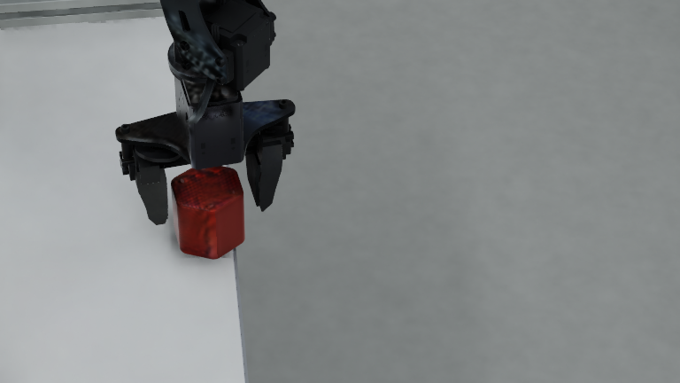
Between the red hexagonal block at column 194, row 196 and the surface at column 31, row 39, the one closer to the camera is the red hexagonal block at column 194, row 196.
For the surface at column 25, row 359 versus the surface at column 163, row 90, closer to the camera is the surface at column 25, row 359.
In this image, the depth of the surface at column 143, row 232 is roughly 99.8 centimetres.
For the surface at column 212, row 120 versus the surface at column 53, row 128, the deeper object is the surface at column 53, row 128.
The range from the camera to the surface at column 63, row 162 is 104.2 centimetres.
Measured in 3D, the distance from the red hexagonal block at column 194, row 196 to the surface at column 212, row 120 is 8.7 centimetres.
